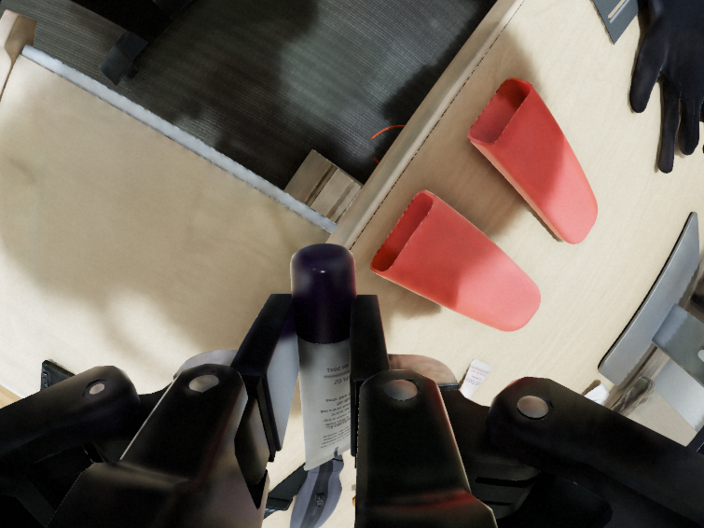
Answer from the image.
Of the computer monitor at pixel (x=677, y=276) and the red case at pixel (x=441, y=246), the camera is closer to the red case.
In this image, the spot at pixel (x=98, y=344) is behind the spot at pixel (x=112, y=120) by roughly 6.0cm.
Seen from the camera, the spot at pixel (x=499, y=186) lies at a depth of 15.6cm.
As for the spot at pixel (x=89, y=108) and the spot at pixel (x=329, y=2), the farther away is the spot at pixel (x=329, y=2).
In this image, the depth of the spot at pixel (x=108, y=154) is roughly 15.5cm.
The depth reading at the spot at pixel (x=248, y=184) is 19.1cm.
